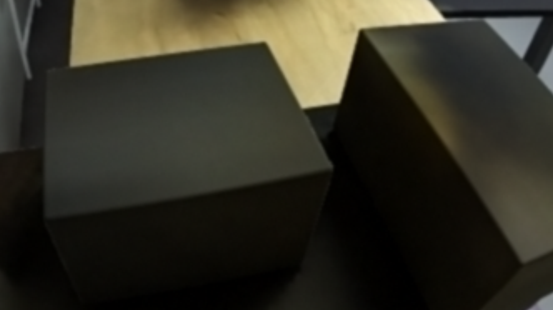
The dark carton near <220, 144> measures 11 centimeters across.
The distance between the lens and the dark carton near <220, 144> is 19 centimeters.
